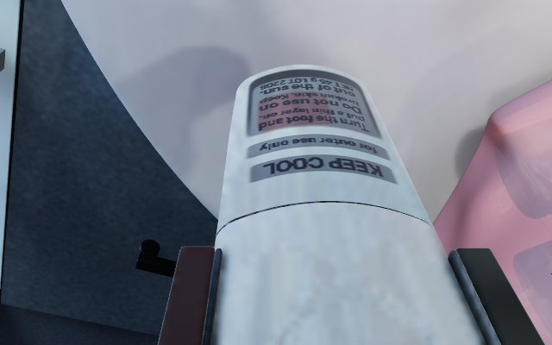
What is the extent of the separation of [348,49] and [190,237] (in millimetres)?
1520

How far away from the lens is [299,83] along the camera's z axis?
0.136 m

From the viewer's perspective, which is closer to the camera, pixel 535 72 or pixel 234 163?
pixel 234 163

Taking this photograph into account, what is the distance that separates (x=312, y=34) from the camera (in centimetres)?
23.6

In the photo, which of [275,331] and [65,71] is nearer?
[275,331]

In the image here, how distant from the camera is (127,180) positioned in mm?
1544

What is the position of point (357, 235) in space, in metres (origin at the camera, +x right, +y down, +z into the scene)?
(0.014, 0.011, 0.080)

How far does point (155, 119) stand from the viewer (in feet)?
0.855

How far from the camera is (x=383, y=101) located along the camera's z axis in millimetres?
257

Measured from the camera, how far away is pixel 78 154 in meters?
1.484

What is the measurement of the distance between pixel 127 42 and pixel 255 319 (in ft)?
0.669

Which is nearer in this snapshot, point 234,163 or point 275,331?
point 275,331

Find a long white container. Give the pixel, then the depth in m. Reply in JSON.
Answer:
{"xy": [302, 131], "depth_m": 0.112}

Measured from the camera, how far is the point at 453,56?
0.244 meters

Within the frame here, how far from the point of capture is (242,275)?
7.6cm

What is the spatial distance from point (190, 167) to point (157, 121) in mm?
35

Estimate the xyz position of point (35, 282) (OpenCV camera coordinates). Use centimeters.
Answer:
(-92.6, 42.4, 179.3)

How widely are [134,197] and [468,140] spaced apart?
1444 mm
